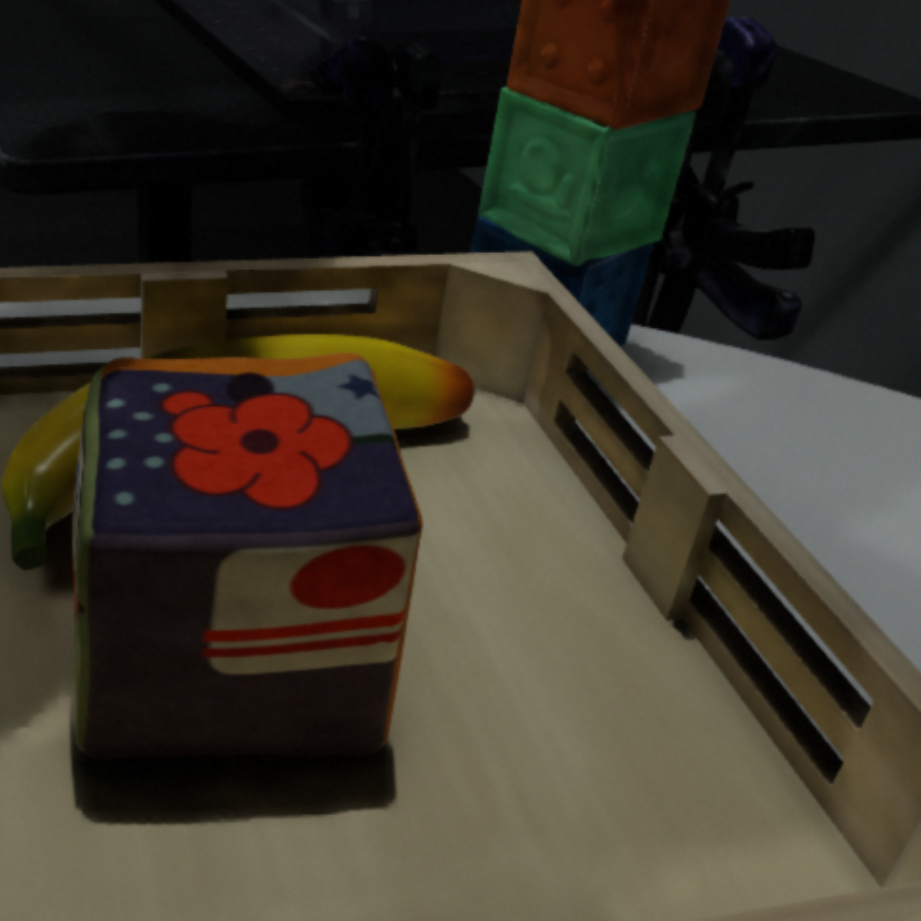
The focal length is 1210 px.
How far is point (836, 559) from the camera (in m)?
0.411
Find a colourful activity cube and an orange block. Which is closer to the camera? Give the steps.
Colourful activity cube: pixel (245, 534), depth ≈ 26.6 cm
Orange block: pixel (587, 40), depth ≈ 43.4 cm
Depths: 26.6 < 43.4
Answer: colourful activity cube
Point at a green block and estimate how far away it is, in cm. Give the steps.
Pixel: (585, 215)
Endpoints: (488, 161), (673, 195)
Span in the image = √((673 − 488)² + (195 − 161)²) = 188 px
Physical span ≈ 7.5 cm
Depth = focal length × physical span / span in the image = 1210 × 7.5 / 188 = 48.3 cm
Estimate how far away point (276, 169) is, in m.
0.650
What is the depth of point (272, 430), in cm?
29.5
